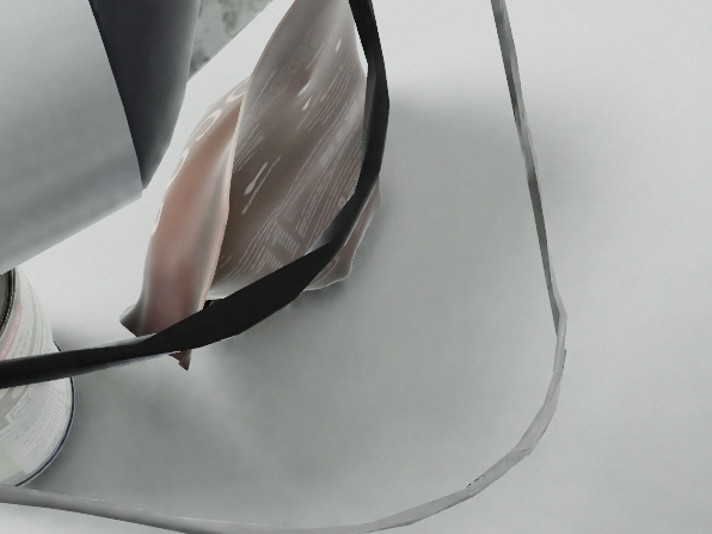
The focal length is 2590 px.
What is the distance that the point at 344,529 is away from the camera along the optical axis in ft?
1.56

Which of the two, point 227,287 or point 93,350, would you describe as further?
point 227,287

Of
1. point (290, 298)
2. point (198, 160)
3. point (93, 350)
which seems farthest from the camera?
point (198, 160)

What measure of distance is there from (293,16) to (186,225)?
84 millimetres

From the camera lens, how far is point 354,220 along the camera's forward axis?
0.52 meters

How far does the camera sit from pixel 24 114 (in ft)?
1.18

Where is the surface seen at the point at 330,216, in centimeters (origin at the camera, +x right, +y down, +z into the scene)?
(-1.0, -1.9, 98.3)

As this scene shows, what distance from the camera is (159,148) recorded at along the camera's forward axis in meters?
0.39

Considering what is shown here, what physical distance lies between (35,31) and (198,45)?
148 mm

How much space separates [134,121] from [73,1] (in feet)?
0.08

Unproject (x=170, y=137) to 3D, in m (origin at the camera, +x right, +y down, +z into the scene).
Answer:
(-0.028, -0.020, 0.394)

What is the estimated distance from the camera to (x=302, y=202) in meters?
0.96

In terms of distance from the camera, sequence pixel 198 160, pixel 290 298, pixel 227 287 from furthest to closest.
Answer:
pixel 227 287 > pixel 198 160 > pixel 290 298

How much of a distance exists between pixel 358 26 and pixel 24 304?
278 millimetres

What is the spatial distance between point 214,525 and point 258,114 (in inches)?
16.81

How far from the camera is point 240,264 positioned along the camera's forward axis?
3.065 feet

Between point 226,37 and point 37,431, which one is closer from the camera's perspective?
point 226,37

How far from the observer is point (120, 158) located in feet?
1.23

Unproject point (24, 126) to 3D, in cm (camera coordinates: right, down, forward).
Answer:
(-4.6, -2.0, 36.1)

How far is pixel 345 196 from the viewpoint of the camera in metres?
0.99

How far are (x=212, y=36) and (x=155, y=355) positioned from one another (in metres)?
0.07

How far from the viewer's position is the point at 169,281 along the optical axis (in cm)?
87.7

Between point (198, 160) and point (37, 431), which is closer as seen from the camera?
point (198, 160)
